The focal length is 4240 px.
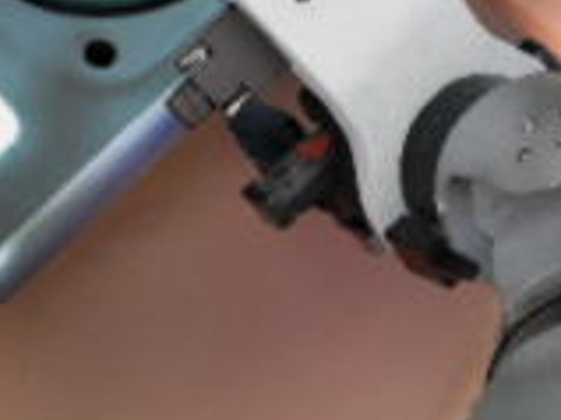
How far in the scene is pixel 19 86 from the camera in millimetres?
1253

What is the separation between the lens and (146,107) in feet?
4.104

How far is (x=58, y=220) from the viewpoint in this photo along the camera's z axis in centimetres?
125.1

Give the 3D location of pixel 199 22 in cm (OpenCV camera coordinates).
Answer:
(-2.4, -5.6, 126.0)

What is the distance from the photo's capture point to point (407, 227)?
45.78 inches

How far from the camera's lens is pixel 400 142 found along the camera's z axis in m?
1.171

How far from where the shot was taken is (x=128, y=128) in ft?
4.097

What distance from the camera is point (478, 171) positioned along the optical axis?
3.697ft

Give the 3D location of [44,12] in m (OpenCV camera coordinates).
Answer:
(-0.070, -0.059, 1.262)

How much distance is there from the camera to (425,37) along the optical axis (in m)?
1.166

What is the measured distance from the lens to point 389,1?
116.2 cm

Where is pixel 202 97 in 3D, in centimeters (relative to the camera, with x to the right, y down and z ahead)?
(-2.1, -3.1, 115.7)
